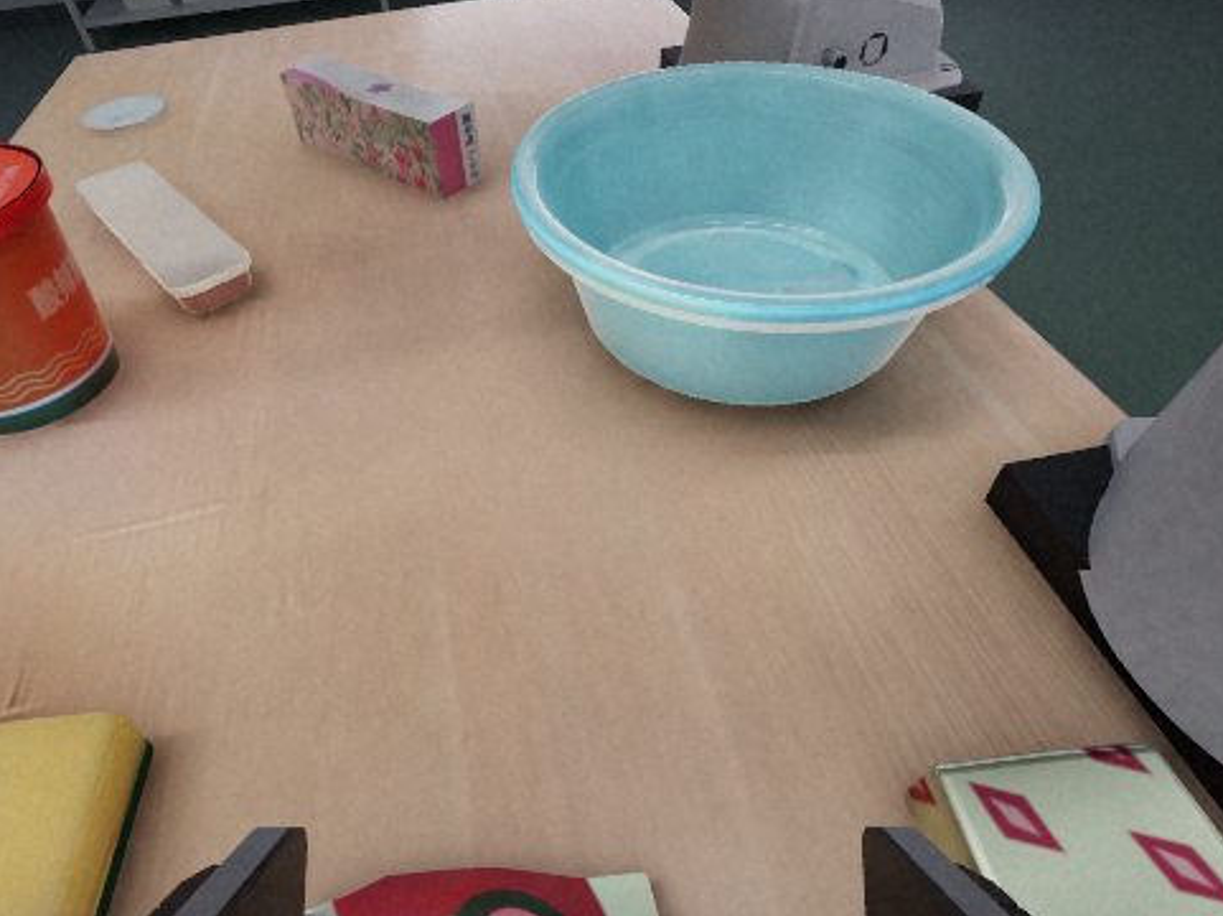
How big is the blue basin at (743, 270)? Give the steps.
Actual size: about 20.4 cm
Edges: (529, 232), (1032, 232)
Apparent size = 1032 - 529 = 503 px
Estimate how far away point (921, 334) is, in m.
0.393
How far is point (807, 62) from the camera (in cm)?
53.0
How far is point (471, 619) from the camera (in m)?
0.286
